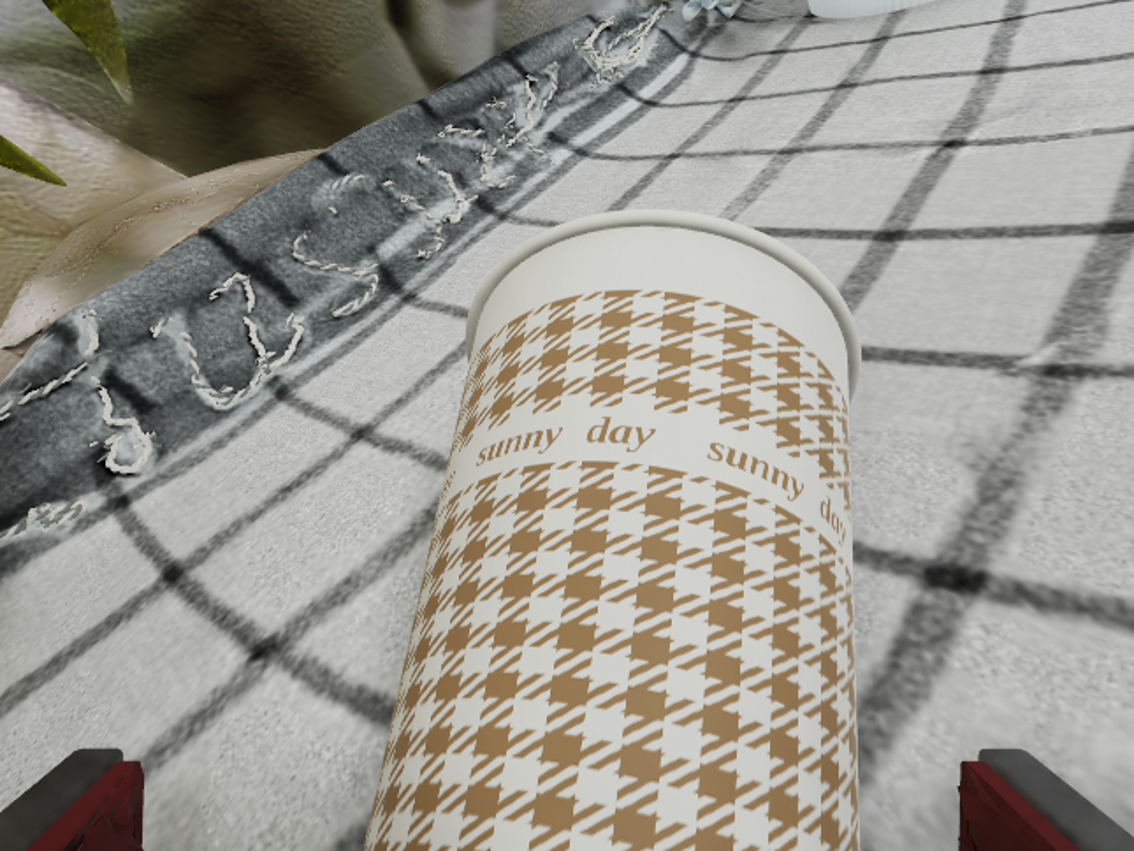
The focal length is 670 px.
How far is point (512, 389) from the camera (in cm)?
9.6
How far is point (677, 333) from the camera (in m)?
0.09
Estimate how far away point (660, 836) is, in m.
0.06
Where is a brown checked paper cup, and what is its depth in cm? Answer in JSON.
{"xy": [697, 558], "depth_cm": 7.3}
